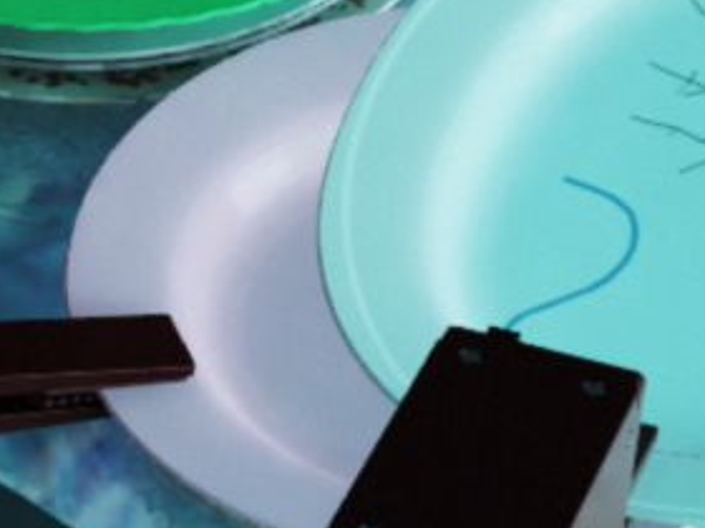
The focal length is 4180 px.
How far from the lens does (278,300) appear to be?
1.214 m

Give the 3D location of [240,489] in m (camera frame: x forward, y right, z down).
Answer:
(1.128, -0.030, 0.061)

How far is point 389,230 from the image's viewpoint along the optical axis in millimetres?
1030

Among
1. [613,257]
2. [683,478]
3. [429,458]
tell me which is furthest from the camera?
[613,257]

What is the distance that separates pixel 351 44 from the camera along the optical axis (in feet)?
4.143

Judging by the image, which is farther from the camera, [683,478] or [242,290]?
[242,290]

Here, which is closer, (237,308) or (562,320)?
(562,320)

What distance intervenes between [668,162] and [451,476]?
0.866 feet

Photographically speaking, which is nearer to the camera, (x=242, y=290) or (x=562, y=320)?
(x=562, y=320)

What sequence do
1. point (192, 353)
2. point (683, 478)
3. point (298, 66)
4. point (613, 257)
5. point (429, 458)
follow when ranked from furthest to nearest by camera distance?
point (298, 66) → point (192, 353) → point (613, 257) → point (683, 478) → point (429, 458)

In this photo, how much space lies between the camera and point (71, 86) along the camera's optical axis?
127.4 cm

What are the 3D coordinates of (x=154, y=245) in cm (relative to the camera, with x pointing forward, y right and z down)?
(120.3, -5.7, -0.5)

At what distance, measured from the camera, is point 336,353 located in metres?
1.198

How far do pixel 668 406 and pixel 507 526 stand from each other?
0.665ft

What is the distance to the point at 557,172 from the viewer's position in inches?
42.10

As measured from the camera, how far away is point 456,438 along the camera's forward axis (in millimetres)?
837

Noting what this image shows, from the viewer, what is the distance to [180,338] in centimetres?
116.7

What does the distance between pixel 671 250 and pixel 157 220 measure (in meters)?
0.211

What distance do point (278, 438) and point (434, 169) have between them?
0.146 metres

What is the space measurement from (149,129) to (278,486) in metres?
0.148

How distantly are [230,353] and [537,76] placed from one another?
0.503 ft

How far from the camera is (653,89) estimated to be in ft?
3.588

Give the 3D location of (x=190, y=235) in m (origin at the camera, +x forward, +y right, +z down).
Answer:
(1.212, -0.047, -0.008)
